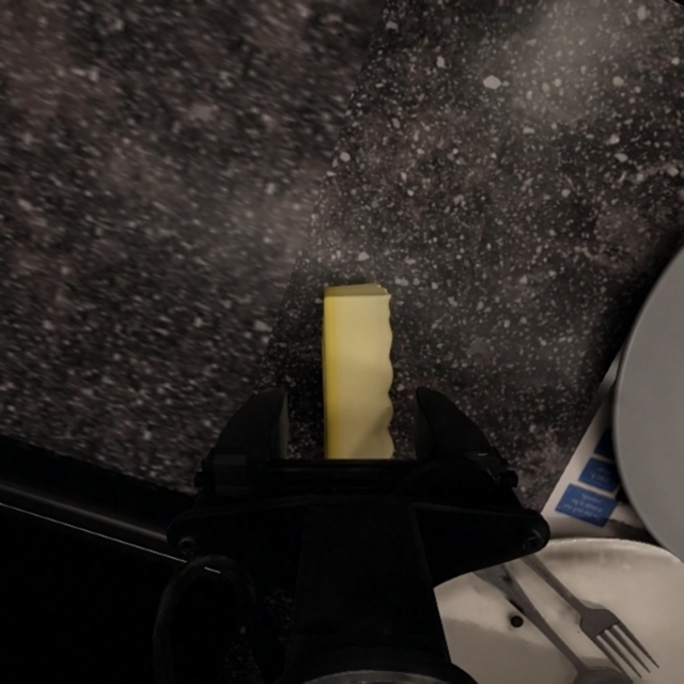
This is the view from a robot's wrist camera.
Of the two, the yellow sponge at <344, 403> and the silver utensil at <593, 675>, the farther is the silver utensil.
distance from the silver fork at <589, 618> to the silver utensil at <593, 675> is roughly 47 millimetres
Between the spot at <631, 222> and the silver fork at <589, 618>, the one that lies farther from the camera is the silver fork at <589, 618>.
Seen from the camera, of the spot at <165, 416> and the spot at <279, 108> the further one is the spot at <165, 416>.
Measured from the camera, the spot at <580, 372> is 225 millimetres away.
The camera sees the spot at <24, 400> at a depth of 229 millimetres.
